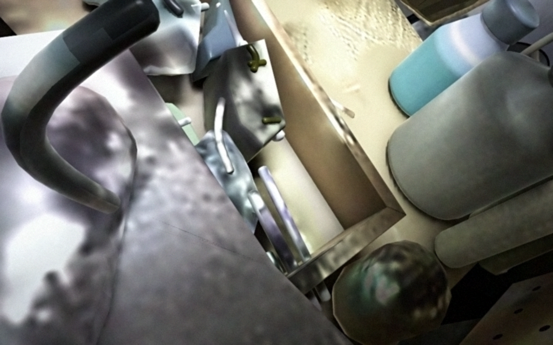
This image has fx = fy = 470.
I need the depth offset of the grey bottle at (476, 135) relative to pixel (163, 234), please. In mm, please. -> Around 88 millimetres.
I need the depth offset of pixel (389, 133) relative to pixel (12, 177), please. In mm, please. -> Around 171 millimetres.
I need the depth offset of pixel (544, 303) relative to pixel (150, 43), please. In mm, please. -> Around 59 millimetres.
